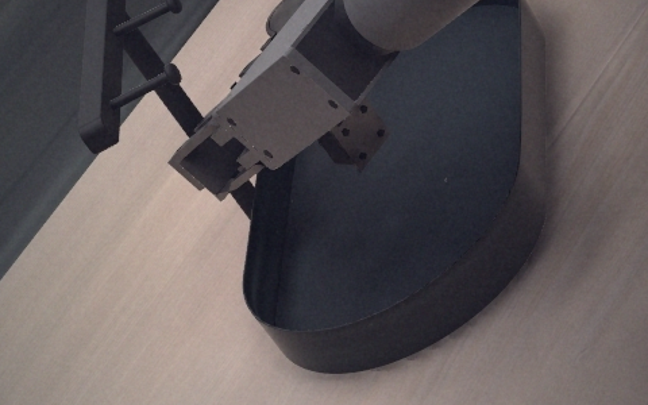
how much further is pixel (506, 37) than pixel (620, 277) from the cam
approximately 22 cm
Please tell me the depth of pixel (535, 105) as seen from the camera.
approximately 130 cm
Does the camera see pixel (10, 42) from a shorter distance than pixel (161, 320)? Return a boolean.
false
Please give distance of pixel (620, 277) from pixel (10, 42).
approximately 151 cm
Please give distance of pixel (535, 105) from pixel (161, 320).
approximately 23 cm
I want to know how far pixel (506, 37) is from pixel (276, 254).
approximately 18 cm
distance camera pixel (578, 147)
approximately 128 cm
